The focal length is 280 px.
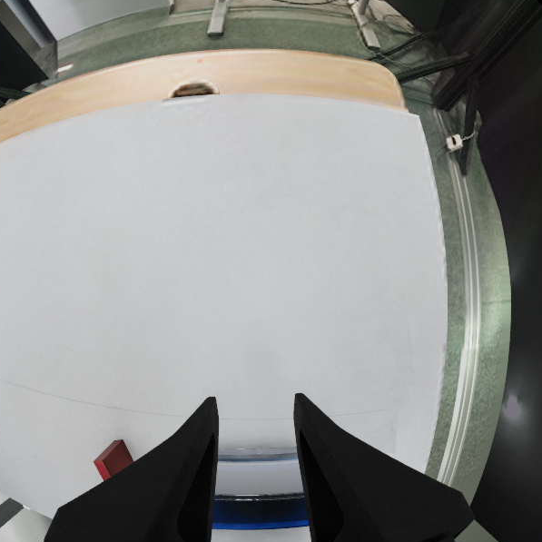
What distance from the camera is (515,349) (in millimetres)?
801

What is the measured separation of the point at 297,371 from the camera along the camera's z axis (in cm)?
21.3

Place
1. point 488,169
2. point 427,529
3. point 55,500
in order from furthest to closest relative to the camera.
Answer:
1. point 488,169
2. point 55,500
3. point 427,529

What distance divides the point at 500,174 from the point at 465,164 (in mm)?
198

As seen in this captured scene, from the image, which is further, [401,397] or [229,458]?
[401,397]

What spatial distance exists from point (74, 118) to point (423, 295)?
0.406m

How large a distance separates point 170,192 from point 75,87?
0.249 metres

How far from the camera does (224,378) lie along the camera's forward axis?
208 millimetres

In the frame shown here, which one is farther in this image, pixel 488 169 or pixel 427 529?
pixel 488 169

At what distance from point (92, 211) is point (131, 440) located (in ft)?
0.707

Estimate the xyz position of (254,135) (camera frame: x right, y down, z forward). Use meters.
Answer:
(-0.013, -0.123, 0.232)

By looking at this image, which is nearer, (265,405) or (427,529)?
(427,529)

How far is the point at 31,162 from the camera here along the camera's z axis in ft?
0.700

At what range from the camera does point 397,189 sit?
23.7 cm

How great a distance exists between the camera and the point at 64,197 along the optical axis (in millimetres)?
213

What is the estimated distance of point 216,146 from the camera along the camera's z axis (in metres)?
0.228

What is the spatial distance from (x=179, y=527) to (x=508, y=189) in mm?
1325

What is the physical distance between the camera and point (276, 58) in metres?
0.267

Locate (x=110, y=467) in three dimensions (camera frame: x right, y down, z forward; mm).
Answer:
(-126, 158, 156)

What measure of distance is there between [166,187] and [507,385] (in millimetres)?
1361

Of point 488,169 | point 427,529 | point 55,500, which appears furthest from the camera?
point 488,169

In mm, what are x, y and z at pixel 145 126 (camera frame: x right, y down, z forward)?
(-119, -143, 226)

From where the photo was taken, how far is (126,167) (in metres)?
0.220
